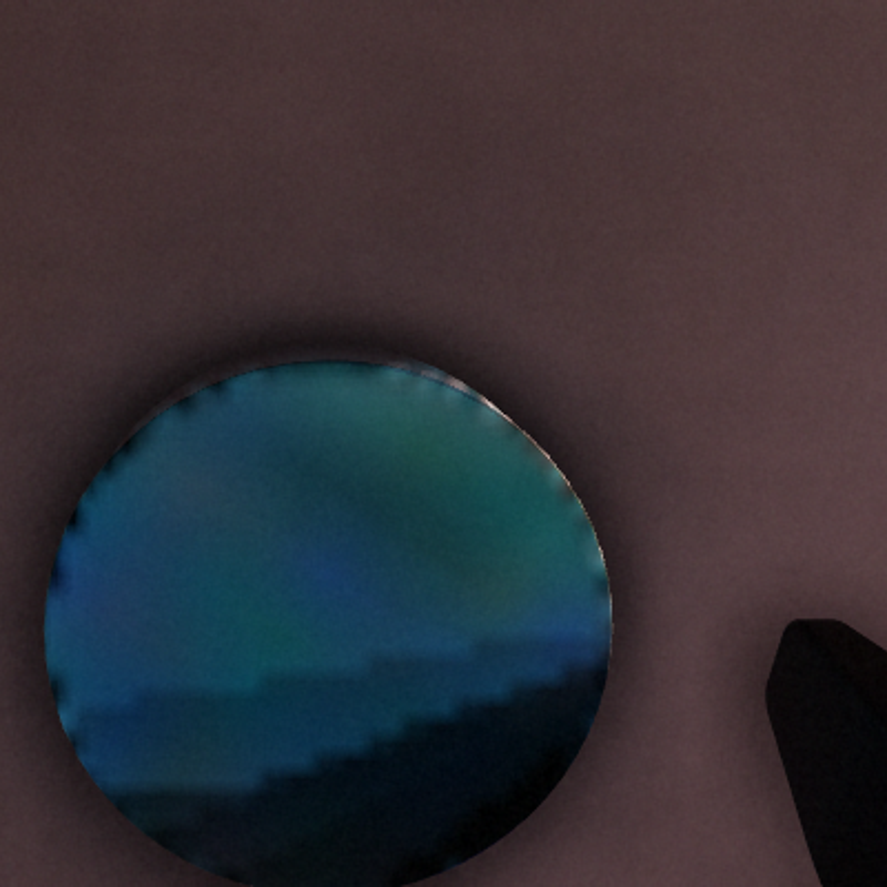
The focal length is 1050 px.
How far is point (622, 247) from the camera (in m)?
0.10
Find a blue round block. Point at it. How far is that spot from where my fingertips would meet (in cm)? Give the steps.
Where the fingertips would meet: at (341, 662), depth ≈ 9.6 cm
Blue round block: at (302, 670), depth ≈ 9.5 cm
Forward = object depth - fingertip depth = 9.5 - 9.6 = -0.1 cm
Right of the fingertips ≈ -0.4 cm
Down from the fingertips ≈ 0.1 cm
Distance = sqrt(forward^2 + right^2 + down^2) = sqrt((-0.1)^2 + (-0.4)^2 + 0.1^2) = 0.4 cm
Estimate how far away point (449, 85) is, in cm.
9.9
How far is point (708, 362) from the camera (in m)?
0.10
